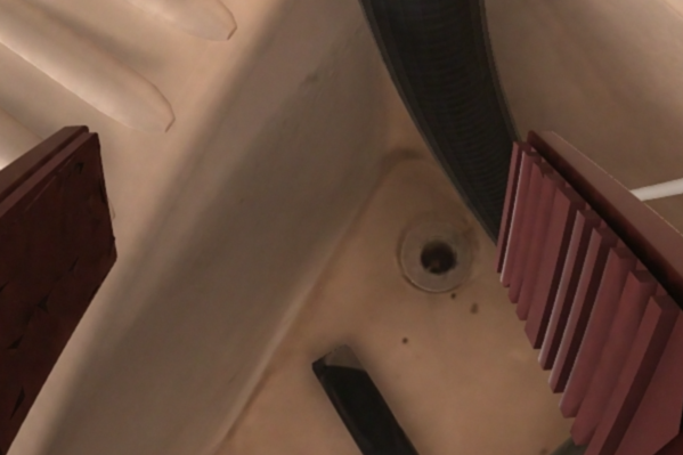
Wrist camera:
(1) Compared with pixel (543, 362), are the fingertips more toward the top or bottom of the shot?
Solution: top
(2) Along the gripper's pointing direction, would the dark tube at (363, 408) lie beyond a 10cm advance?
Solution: yes
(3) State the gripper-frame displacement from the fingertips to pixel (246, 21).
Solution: left by 1.6cm / up by 1.9cm / forward by 6.0cm
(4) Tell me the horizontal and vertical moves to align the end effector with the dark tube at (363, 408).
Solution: right by 3.3cm / down by 23.9cm
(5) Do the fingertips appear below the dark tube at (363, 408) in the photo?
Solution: no
